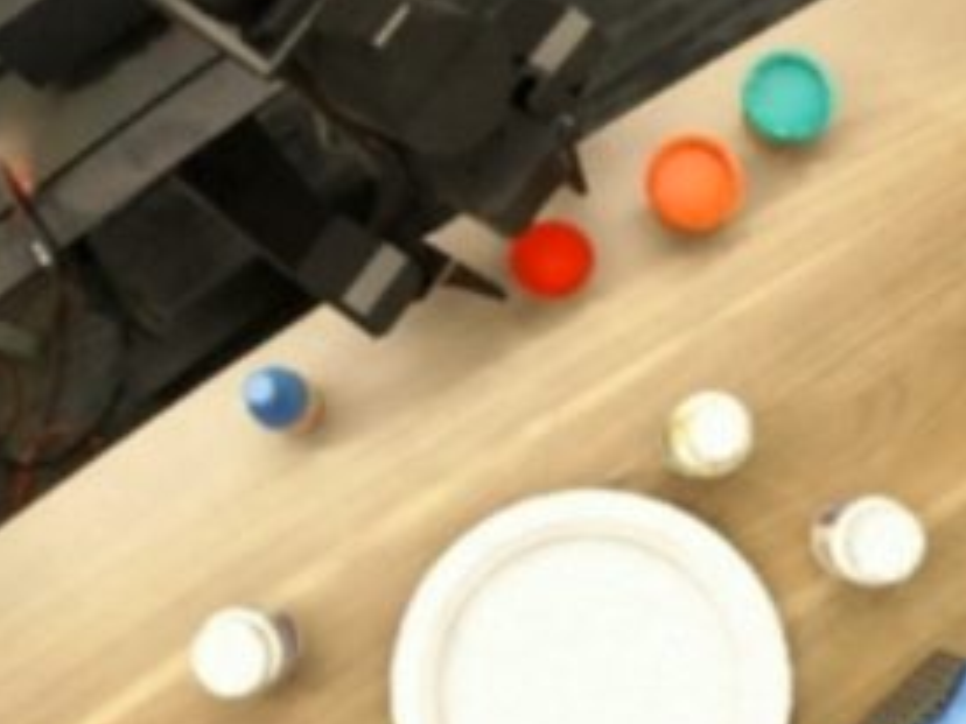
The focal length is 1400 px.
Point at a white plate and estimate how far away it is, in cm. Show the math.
Location: (635, 690)
Opposite edges: (392, 687), (791, 687)
Apparent span = 791 - 392 = 399 px
Real span ≈ 21.8 cm
Distance from the camera = focal length · real span / apparent span = 1400 · 21.8 / 399 = 76.5 cm
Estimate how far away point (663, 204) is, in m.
0.721
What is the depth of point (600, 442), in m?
0.773
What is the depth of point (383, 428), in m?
0.768
